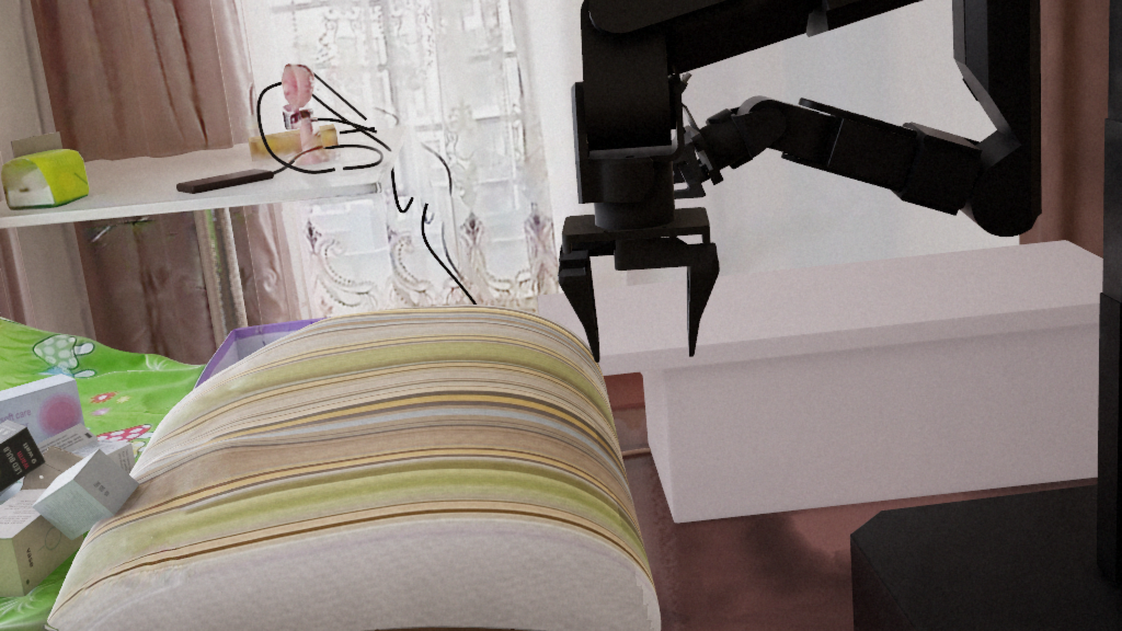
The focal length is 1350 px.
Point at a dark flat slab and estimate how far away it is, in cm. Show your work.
Location: (263, 175)
Edges: (177, 190), (272, 172)
Span in pixels = √((272 - 177)² + (190 - 172)²) = 97 px
Real span ≈ 16.5 cm
Depth = focal length · real span / span in pixels = 1350 · 16.5 / 97 = 229.6 cm
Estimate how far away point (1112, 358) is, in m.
1.573
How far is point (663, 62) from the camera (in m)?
0.911
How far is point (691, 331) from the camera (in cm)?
96.0
